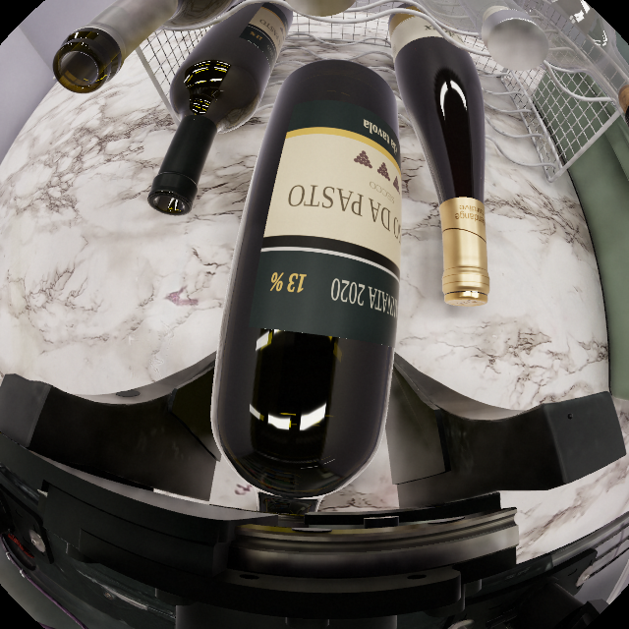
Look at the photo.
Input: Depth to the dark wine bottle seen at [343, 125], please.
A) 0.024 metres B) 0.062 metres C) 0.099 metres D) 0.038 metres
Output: C
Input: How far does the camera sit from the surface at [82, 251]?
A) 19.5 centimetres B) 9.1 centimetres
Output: A
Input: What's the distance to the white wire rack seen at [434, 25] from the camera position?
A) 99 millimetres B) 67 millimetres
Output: A
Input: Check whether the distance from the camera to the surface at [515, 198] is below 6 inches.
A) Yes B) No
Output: B
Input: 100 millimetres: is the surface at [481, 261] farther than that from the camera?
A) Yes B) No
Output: A
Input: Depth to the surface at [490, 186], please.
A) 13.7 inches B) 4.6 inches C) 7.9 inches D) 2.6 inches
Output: C
